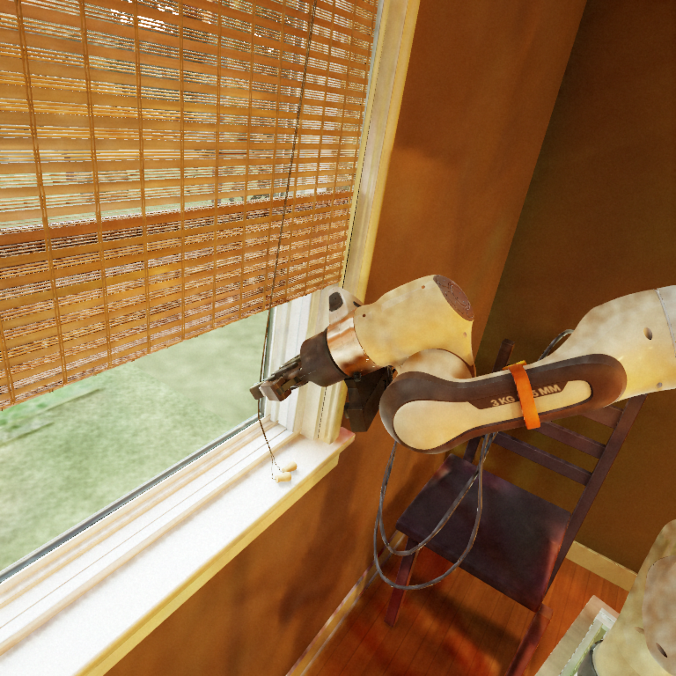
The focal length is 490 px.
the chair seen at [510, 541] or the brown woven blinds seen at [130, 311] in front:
The brown woven blinds
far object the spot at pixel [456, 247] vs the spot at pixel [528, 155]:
The spot at pixel [528, 155]
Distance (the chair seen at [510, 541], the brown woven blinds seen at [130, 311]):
1.5 meters
